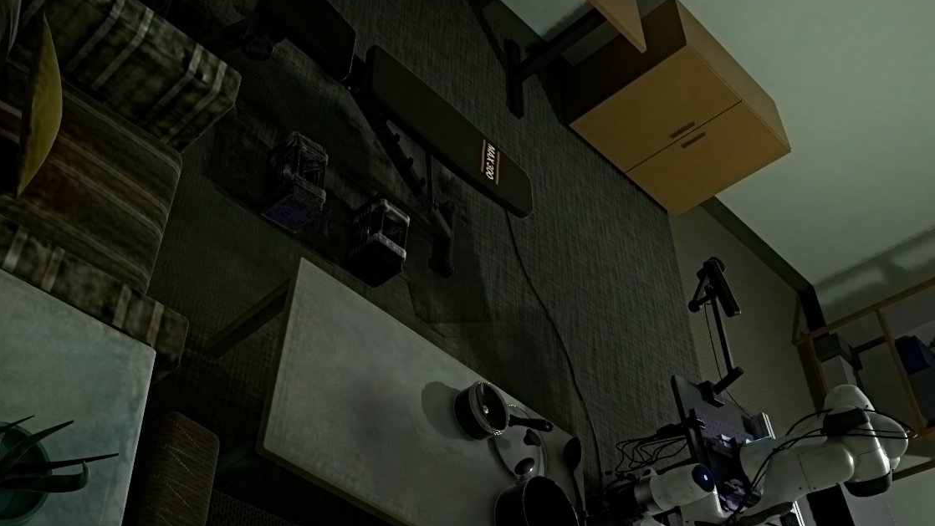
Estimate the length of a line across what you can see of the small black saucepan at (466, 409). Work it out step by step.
True span ≈ 14.0 cm
Edges: (458, 392), (481, 440)
Span in pixels = √((481 - 458)² + (440 - 392)²) = 53 px
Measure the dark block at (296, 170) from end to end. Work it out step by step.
True span ≈ 32.8 cm
Edges: (290, 230), (301, 133)
Span in pixels = √((301 - 290)² + (230 - 133)²) = 98 px
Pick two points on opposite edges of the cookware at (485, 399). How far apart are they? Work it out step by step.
True span ≈ 15.1 cm
Edges: (476, 381), (502, 433)
Span in pixels = √((502 - 476)² + (433 - 381)²) = 58 px
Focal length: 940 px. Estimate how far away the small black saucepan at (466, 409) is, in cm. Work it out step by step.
Depth = focal length · true span / span in pixels = 940 · 14.0 / 53 = 248.3 cm
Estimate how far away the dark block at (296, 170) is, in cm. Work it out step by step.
Depth = focal length · true span / span in pixels = 940 · 32.8 / 98 = 314.6 cm
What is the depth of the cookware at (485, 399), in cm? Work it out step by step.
Depth = focal length · true span / span in pixels = 940 · 15.1 / 58 = 244.7 cm
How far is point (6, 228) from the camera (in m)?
1.60
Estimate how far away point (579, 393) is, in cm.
388.5
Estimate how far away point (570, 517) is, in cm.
249.0
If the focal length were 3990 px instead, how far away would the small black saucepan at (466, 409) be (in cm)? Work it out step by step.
Depth = focal length · true span / span in pixels = 3990 · 14.0 / 53 = 1054.0 cm
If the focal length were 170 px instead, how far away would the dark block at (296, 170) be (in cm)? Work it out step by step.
Depth = focal length · true span / span in pixels = 170 · 32.8 / 98 = 56.9 cm
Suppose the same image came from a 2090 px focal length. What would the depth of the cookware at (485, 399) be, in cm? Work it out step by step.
Depth = focal length · true span / span in pixels = 2090 · 15.1 / 58 = 544.1 cm
